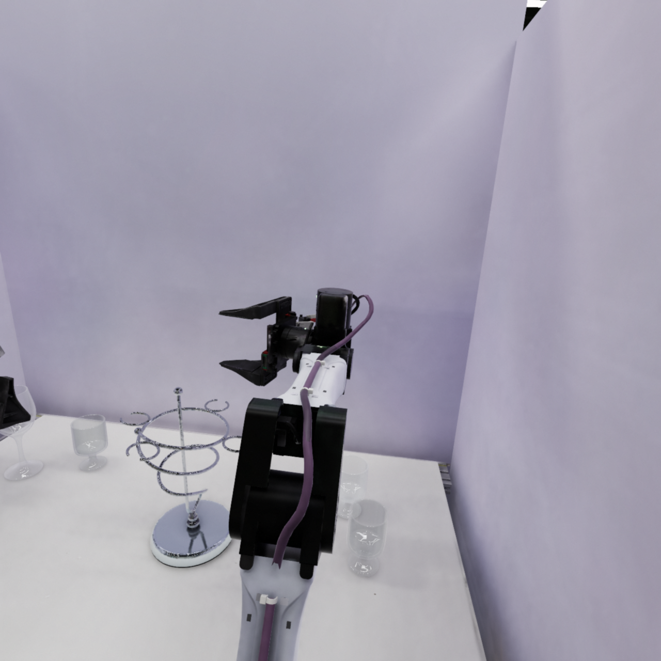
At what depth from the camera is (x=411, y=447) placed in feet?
3.427

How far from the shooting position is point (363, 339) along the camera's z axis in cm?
97.3

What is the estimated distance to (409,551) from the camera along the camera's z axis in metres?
0.753

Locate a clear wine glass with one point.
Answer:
(374, 529)

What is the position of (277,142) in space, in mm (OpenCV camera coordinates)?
(-117, -411, 866)

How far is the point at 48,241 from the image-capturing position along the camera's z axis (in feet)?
3.269

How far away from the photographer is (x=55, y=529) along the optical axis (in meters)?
0.750

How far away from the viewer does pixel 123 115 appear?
88.8 centimetres

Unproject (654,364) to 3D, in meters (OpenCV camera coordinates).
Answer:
(0.271, 0.028, 0.332)

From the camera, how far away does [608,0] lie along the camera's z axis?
444 mm

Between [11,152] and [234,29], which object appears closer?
[234,29]

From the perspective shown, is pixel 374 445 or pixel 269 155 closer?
pixel 269 155

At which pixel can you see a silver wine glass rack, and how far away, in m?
(195, 522), 0.744 m

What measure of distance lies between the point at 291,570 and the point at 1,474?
2.956 feet

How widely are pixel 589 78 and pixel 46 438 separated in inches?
51.66

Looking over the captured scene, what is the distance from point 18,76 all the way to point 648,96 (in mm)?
1178

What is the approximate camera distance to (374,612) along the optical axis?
63.4 centimetres

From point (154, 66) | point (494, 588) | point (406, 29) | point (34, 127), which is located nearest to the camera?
point (494, 588)

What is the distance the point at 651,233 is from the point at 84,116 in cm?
107.9
